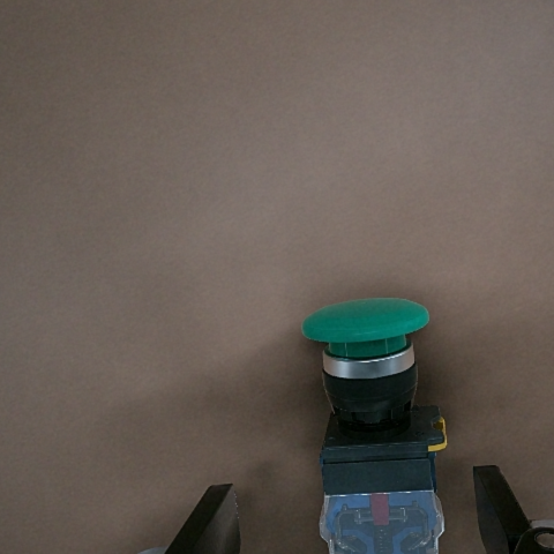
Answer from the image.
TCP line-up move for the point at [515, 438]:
5.4 centimeters right and 1.2 centimeters up
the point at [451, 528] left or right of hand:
right
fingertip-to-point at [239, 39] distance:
15.7 centimeters
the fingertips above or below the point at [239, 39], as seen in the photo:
below
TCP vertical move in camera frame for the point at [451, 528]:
down
